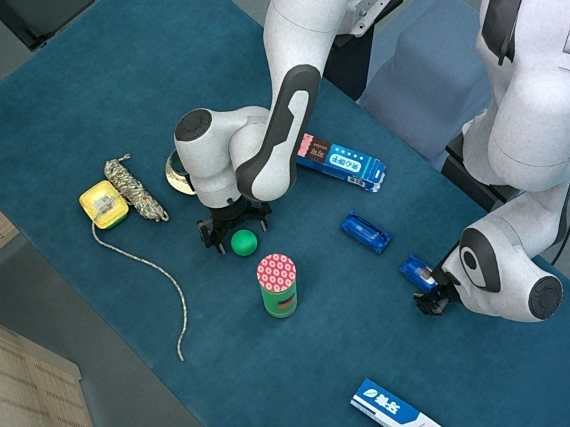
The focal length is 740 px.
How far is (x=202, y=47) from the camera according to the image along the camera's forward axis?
1.693 meters

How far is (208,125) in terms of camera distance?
3.981 feet

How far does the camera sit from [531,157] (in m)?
0.940

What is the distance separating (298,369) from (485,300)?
0.400m

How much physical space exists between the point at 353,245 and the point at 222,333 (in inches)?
12.57

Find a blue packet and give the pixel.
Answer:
(354, 220)

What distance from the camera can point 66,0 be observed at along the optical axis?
2106mm

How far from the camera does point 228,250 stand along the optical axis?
151.5 centimetres

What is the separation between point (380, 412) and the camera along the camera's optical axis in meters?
1.345

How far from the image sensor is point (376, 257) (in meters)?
1.500

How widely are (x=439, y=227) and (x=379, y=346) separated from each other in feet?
0.916

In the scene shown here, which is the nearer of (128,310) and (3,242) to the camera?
(128,310)

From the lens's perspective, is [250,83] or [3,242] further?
[3,242]

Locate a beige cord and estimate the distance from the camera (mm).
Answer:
[129, 255], 1513 mm

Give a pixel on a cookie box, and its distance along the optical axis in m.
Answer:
(322, 151), 1.535 m

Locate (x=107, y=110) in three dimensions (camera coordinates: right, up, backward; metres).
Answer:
(-0.393, 0.228, -1.641)

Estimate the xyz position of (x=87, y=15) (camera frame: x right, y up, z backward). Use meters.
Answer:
(-0.462, 0.464, -1.734)

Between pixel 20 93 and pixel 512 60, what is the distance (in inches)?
45.26

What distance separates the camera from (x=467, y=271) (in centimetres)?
119.5

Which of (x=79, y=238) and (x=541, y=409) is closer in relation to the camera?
(x=541, y=409)
